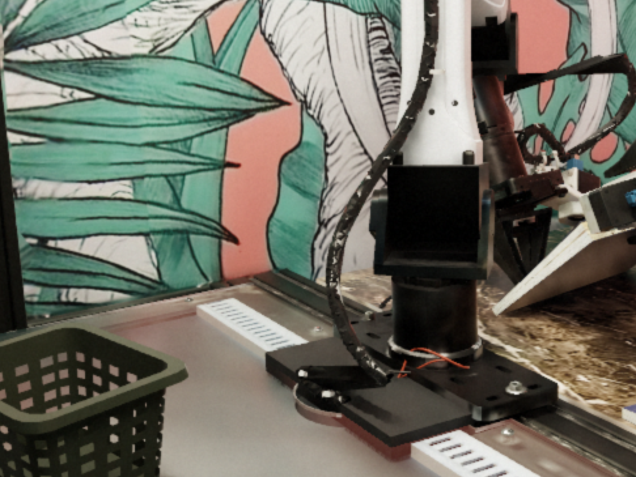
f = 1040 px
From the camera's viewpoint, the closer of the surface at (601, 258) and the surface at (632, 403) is the surface at (632, 403).
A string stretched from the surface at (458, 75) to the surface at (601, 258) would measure 248 millimetres.
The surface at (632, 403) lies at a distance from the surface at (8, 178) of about 535 millimetres.
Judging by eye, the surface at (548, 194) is 939 millimetres from the camera.
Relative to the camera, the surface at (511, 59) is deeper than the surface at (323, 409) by 209 millimetres.
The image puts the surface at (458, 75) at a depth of 751 millimetres.
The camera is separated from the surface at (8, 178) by 895 millimetres.
